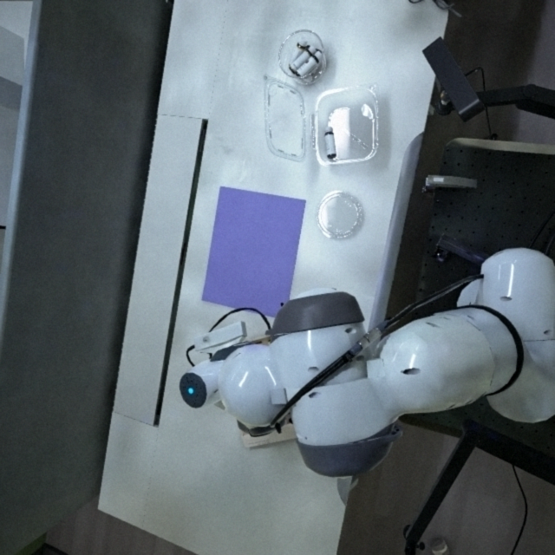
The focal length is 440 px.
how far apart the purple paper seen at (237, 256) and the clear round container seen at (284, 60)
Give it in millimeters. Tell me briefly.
I'd say 526 millimetres.
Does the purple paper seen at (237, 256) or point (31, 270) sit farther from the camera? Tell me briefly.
It's the purple paper seen at (237, 256).
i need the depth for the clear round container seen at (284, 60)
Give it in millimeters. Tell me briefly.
Estimated at 1143 millimetres.
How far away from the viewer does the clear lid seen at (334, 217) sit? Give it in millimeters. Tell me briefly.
Maybe 1154 millimetres.
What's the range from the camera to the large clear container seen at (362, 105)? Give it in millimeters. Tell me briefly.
1123 millimetres, roughly.
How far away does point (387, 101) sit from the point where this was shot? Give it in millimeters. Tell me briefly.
1104 millimetres or so.
